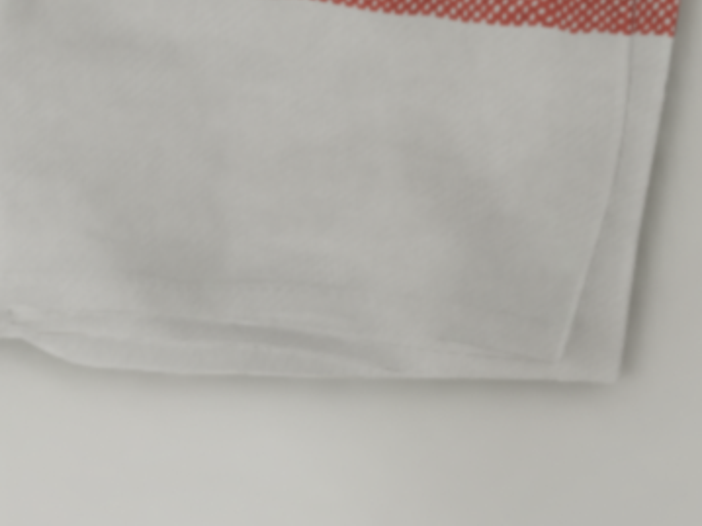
What is the distance between the camera and pixel (564,523), in centimeters? Use a full sentence. -> Measured from the camera, pixel (564,523) is 35.0 cm away.
Does pixel (317,20) fall at a range of less than 17 cm from the camera? -> no
Tell me the distance between the camera and pixel (560,128). Measure in centimeters. Use a full sentence. -> Pixel (560,128) appears at a camera distance of 30.9 cm.
distance camera pixel (298,397)
Measure in centimeters. Use a full sentence. -> The distance from the camera to pixel (298,397) is 33.1 cm.
How far is pixel (190,18) from where the picture was taken, in centimeters? Use a full sentence. -> Seen from the camera, pixel (190,18) lies at a depth of 29.2 cm.
Work out how far pixel (671,290) is from the camera's viewpoint. Measure in centimeters. Use a full sentence. -> From the viewpoint of this photo, pixel (671,290) is 33.2 cm away.
If you stretched a string from pixel (317,20) straight to pixel (560,128), how long would it be, in centimeters? Use a full sentence. -> Between pixel (317,20) and pixel (560,128), the distance is 5.3 cm.
